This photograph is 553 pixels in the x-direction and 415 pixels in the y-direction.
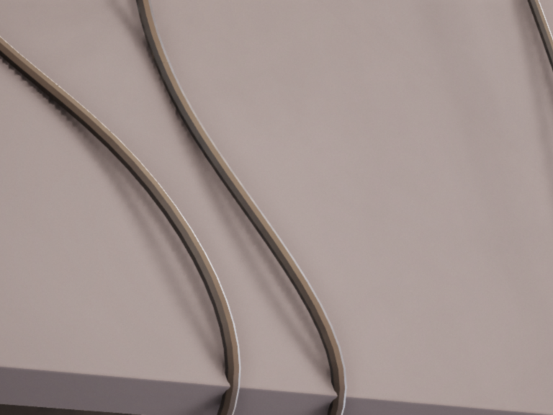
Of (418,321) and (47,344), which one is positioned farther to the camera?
(418,321)

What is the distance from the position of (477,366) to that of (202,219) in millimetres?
103

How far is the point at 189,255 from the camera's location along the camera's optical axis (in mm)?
777

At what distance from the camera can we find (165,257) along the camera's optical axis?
0.770 m

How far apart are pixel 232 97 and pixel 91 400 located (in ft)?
0.447

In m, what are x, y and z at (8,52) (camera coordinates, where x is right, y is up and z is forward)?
(-0.077, 0.044, 0.775)

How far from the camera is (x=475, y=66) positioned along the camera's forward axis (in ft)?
3.054

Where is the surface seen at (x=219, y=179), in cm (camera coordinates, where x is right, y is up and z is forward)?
(-1.7, 0.8, 80.7)

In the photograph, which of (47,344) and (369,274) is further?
(369,274)

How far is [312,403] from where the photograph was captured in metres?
0.780

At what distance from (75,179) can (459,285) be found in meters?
0.145

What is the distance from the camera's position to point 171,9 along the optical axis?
84.1 cm

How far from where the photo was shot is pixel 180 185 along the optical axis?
793 millimetres

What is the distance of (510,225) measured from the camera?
0.887 meters

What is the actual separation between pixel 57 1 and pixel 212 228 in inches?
3.31

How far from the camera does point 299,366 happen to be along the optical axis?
2.553 feet

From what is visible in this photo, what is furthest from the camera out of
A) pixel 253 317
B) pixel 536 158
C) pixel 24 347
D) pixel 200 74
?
pixel 536 158

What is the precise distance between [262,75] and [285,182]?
0.141ft

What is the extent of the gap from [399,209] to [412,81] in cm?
6.4

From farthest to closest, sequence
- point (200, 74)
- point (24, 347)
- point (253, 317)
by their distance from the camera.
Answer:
point (200, 74) → point (253, 317) → point (24, 347)

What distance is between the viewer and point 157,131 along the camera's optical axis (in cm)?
80.1

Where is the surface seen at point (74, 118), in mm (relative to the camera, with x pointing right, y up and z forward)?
(-58, 26, 781)

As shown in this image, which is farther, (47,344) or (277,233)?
(277,233)
